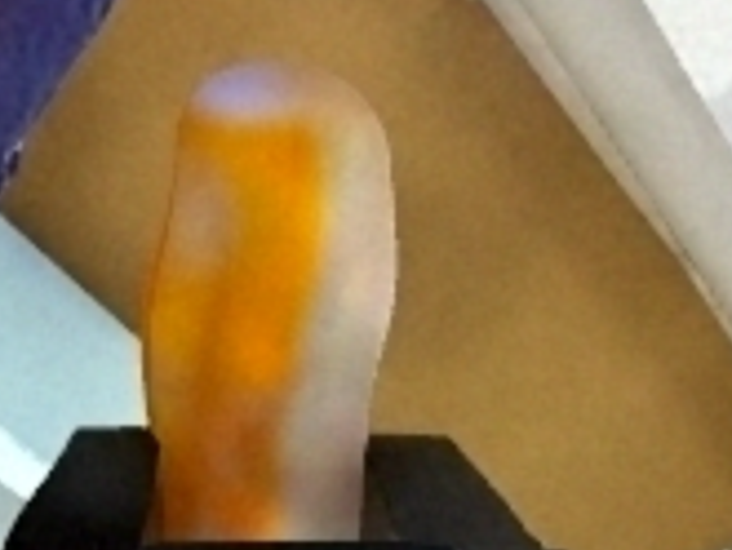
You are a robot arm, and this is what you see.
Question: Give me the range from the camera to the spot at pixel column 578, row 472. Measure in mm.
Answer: 351

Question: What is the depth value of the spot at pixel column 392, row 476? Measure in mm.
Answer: 128

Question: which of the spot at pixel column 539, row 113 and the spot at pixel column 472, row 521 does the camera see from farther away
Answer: spot at pixel column 539, row 113

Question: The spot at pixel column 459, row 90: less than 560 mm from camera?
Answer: yep

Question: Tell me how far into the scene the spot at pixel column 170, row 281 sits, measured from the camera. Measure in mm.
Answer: 120

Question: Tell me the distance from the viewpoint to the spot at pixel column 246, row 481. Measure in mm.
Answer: 122

